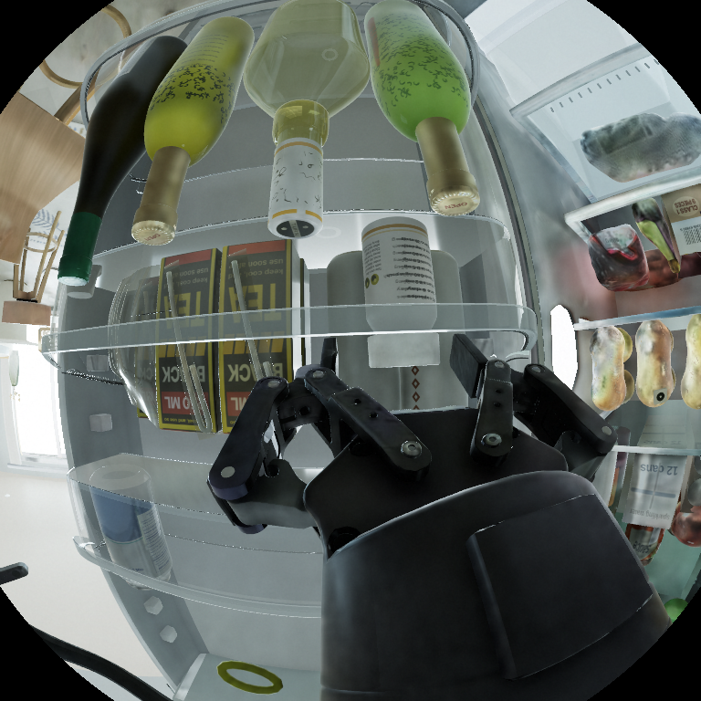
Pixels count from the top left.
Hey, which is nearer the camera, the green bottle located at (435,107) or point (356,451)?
Point (356,451)

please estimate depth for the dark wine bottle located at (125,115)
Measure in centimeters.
12.6cm

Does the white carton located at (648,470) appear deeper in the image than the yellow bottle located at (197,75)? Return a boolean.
True

